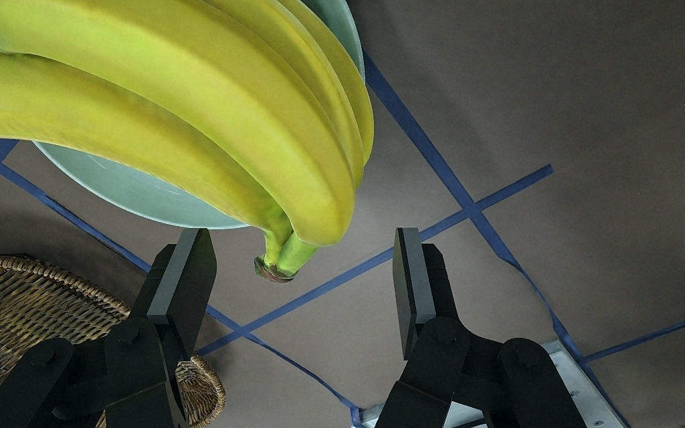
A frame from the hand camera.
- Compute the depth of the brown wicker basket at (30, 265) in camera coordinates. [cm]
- 31.1 cm.
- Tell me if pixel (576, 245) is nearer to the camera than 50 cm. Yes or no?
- Yes
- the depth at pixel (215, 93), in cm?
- Close to 14.3 cm.
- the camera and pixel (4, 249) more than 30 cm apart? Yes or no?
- Yes
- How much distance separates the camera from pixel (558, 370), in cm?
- It's 43.2 cm away.
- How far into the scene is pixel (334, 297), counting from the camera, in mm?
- About 389 mm.
